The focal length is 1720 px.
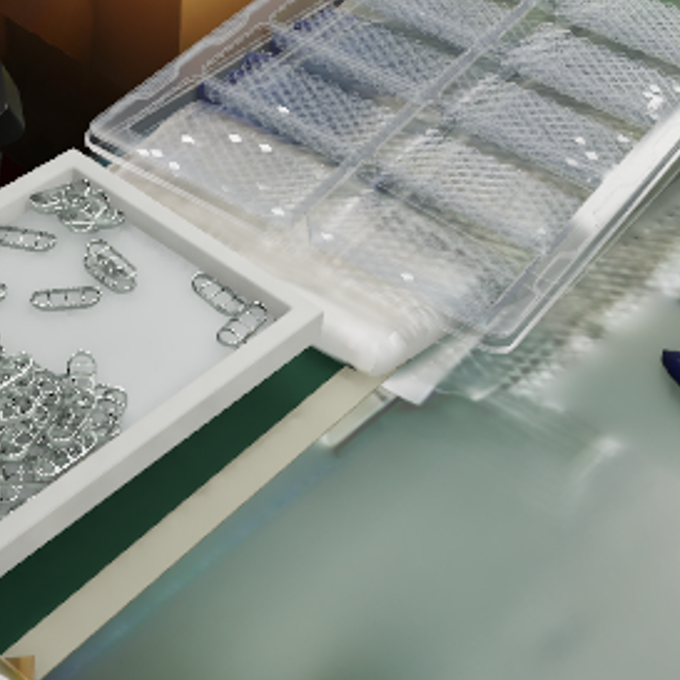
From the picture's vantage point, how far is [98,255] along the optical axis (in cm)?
137.5

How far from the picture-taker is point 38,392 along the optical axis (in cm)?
126.1

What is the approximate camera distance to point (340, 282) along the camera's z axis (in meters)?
1.415

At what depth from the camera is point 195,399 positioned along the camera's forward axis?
1.249 meters

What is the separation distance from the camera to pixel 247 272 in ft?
4.441

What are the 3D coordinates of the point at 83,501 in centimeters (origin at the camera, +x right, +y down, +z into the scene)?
(-17.7, 11.1, 119.0)

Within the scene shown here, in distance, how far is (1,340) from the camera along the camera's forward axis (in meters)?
1.304

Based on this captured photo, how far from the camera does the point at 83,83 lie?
1.938m

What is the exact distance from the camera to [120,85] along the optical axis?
6.207 feet
